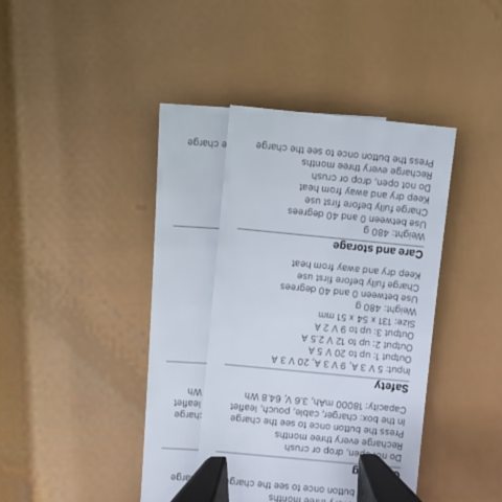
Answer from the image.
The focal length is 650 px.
the spot at pixel (182, 316) lateral offset from jaws (centimetres)	left by 2.3
jaws-to-spot at pixel (188, 27) translation (centimetres)	left by 2.2, up by 7.0, forward by 6.2
fingertips to the spot at pixel (43, 207) (centimetres)	left by 5.3, up by 3.4, forward by 4.8
TCP to the spot at pixel (182, 316) along tool axis (centimetres)	3.8
